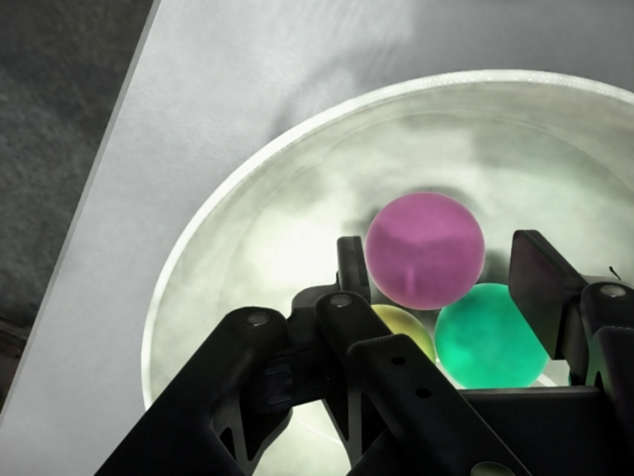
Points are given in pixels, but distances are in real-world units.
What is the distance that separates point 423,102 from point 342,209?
2.12 inches

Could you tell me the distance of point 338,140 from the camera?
16.9cm

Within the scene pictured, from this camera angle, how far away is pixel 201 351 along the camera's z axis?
108 mm

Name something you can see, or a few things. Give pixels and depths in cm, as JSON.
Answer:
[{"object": "pink ball", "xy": [430, 268], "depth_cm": 16.7}]

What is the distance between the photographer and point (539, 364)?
185 millimetres

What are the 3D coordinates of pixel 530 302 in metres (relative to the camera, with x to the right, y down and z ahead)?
(0.059, 0.018, 0.154)

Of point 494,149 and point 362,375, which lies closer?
point 362,375

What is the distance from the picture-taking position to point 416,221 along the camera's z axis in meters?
0.170

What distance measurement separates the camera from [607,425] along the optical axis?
89 mm

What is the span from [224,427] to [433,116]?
112 millimetres

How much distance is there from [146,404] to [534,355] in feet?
0.402

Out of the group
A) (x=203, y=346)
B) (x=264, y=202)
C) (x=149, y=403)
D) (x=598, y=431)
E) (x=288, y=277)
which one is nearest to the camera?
(x=598, y=431)

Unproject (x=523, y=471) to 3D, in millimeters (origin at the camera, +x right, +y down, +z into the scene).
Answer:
(27, 31, 73)

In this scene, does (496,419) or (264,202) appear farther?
(264,202)

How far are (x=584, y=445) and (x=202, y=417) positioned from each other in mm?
60

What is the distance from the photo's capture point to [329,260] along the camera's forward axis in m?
0.209

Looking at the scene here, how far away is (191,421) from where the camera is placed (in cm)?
8.9

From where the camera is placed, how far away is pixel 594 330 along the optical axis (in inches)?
4.31
